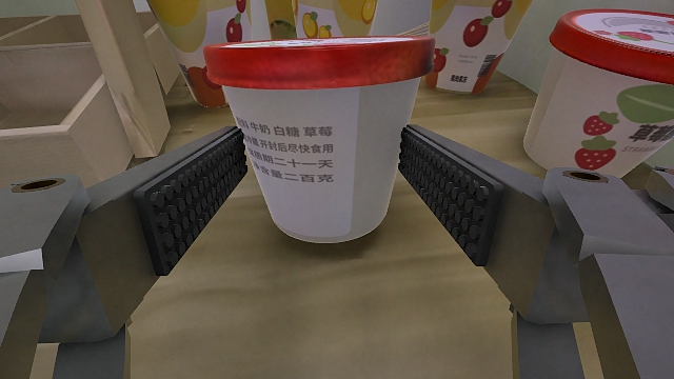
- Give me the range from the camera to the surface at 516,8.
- 9.4 inches
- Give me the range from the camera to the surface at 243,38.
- 10.3 inches
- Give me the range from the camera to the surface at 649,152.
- 7.1 inches
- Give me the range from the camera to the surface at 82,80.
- 10.0 inches
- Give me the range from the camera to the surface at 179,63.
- 9.9 inches
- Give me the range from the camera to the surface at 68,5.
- 13.8 inches
